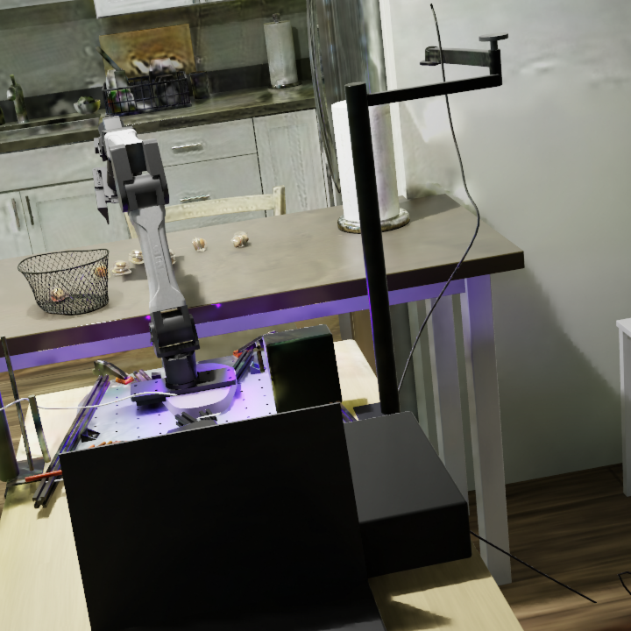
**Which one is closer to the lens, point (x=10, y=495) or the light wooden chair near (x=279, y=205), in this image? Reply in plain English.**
For point (x=10, y=495) versus the light wooden chair near (x=279, y=205), closer to the camera is point (x=10, y=495).

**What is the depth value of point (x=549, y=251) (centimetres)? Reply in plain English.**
Point (x=549, y=251) is at a depth of 293 centimeters.

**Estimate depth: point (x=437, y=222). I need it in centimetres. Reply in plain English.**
Along the camera's viewing axis, point (x=437, y=222) is 257 centimeters out.

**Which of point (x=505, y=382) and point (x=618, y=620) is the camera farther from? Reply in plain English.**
Of point (x=505, y=382) and point (x=618, y=620), the one sitting further away is point (x=505, y=382).

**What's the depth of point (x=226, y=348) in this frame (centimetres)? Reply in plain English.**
Along the camera's viewing axis, point (x=226, y=348) is 276 centimeters out.

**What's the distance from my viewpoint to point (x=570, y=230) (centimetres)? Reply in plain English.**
The picture puts point (x=570, y=230) at a depth of 292 centimeters.

